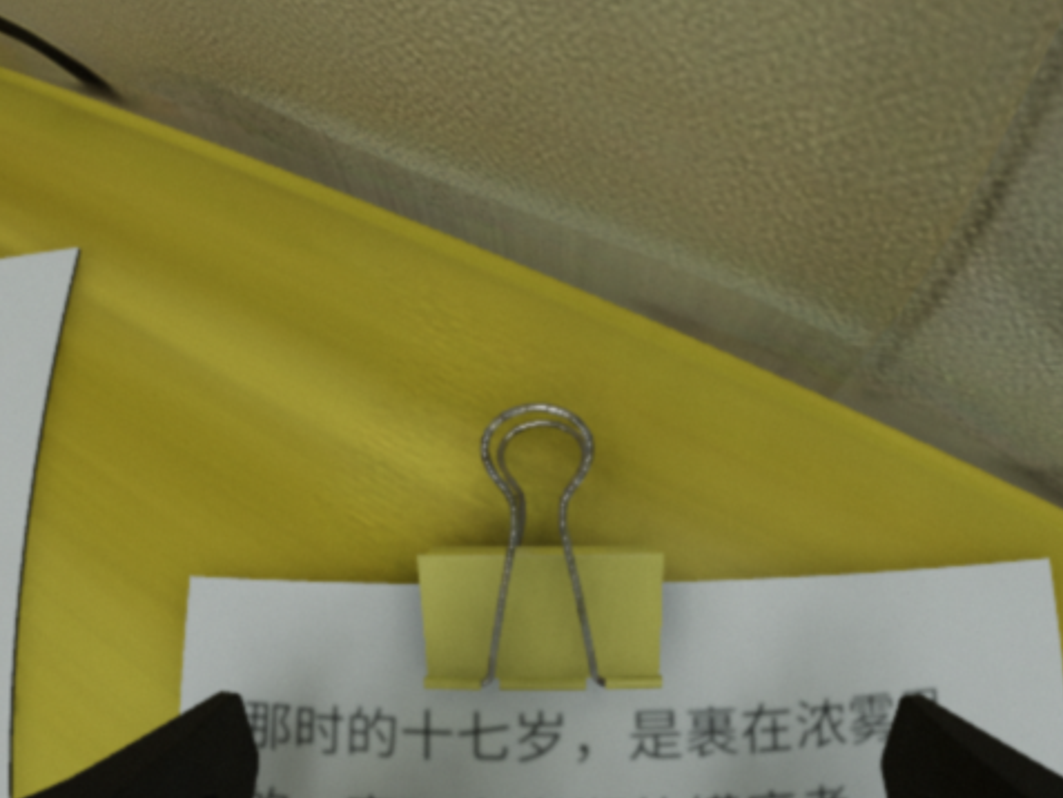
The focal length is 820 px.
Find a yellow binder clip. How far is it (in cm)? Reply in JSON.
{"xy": [498, 598], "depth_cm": 16.0}
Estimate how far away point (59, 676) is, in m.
0.17
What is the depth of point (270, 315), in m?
0.21
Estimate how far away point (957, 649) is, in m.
0.17
